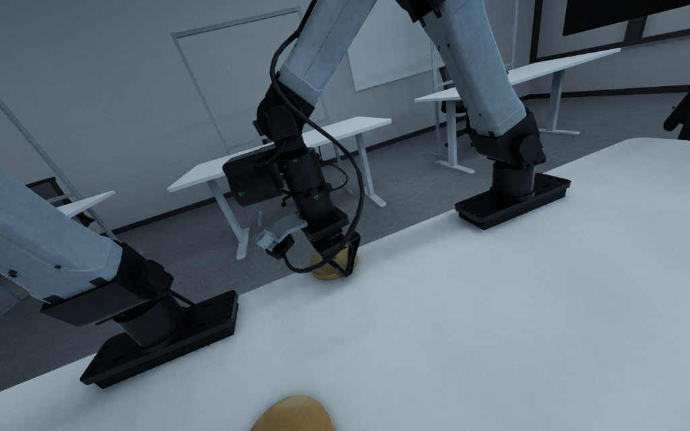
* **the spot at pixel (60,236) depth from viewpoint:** 22.2cm
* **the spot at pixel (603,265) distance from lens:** 30.3cm
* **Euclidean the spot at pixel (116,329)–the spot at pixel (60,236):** 195.5cm
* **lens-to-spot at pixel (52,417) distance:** 30.6cm
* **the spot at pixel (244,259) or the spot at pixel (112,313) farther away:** the spot at pixel (244,259)
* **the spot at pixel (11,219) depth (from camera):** 18.9cm
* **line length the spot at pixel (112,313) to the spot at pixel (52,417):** 18.4cm
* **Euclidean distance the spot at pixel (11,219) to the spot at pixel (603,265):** 60.7cm
